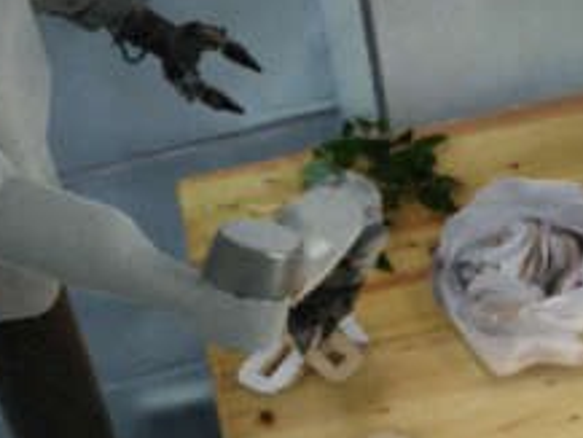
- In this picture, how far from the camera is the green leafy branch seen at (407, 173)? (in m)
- 2.69 meters
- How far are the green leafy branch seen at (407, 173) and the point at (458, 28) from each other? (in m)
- 0.24 meters
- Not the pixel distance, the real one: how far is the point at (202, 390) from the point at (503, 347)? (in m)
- 0.94 meters
